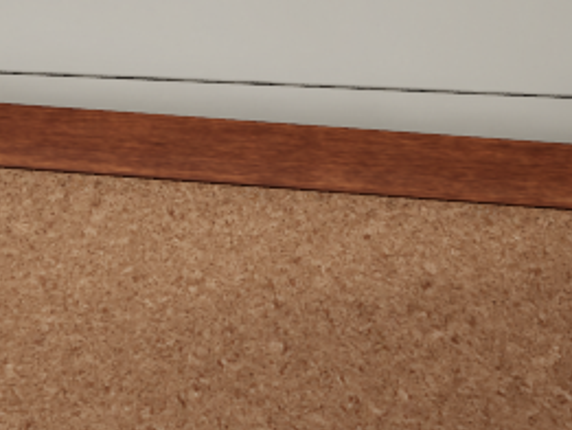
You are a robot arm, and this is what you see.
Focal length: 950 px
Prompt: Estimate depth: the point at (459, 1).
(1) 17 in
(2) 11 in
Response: 2

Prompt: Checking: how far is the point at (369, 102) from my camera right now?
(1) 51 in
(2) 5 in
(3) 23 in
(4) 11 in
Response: 4

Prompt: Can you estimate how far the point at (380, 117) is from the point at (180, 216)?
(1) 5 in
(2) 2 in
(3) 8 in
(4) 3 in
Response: 4

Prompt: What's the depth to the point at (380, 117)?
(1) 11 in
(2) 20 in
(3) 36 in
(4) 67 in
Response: 1

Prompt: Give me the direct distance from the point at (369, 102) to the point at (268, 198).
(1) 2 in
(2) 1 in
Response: 1

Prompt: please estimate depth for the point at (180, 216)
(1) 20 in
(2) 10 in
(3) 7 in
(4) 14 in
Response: 2

